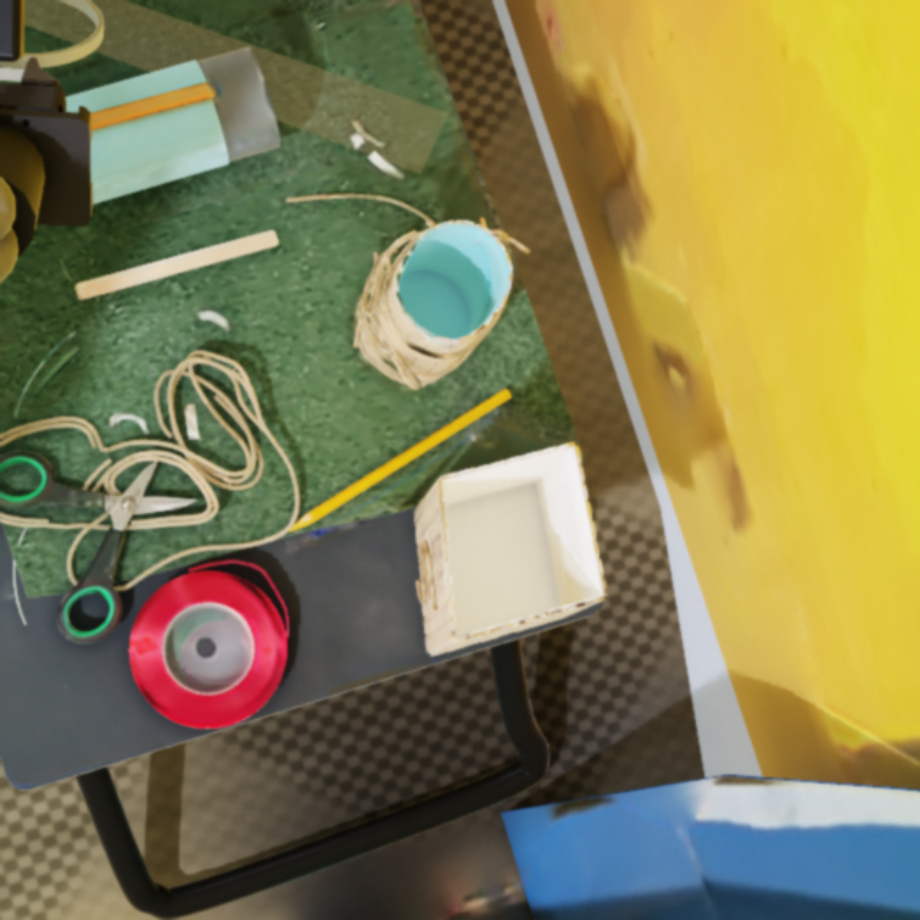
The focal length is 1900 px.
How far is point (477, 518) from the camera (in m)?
1.191
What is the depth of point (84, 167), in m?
0.968
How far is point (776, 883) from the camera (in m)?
1.163
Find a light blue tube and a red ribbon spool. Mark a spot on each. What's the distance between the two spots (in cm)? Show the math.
Light blue tube: pixel (227, 105), depth ~ 115.0 cm
Red ribbon spool: pixel (183, 621), depth ~ 116.0 cm
Offset across the image ~ 31.4 cm
Depth offset = 116.0 - 115.0 = 1.0 cm
Straight-line distance = sqrt(offset across the image**2 + depth offset**2) = sqrt(31.4**2 + 1.0**2) = 31.4 cm
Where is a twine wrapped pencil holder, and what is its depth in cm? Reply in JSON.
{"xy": [449, 316], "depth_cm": 120.7}
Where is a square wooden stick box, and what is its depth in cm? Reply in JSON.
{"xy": [525, 557], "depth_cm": 119.1}
